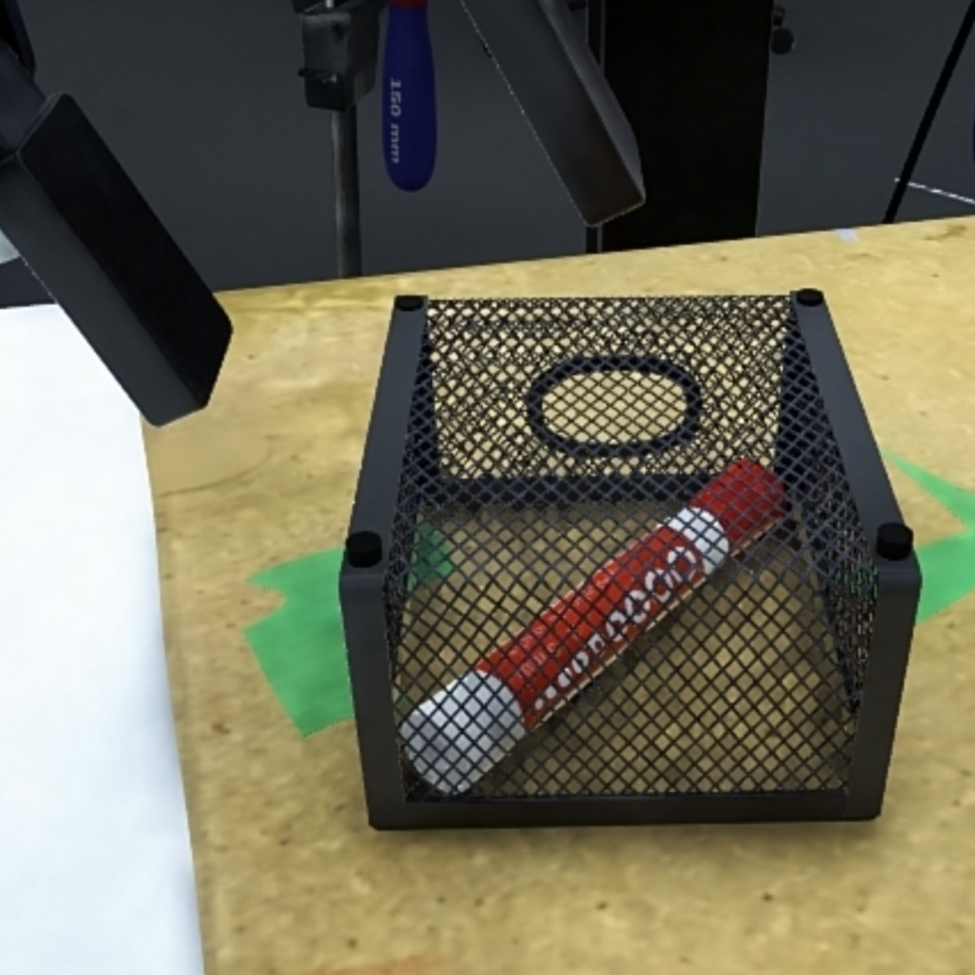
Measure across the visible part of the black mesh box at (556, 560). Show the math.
True span ≈ 9.9 cm
Edges: (341, 564), (915, 554)
Apparent span = √((915 − 341)² + (564 − 554)²) = 574 px
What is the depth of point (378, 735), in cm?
26.6
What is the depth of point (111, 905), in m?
0.26
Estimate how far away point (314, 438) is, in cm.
40.0
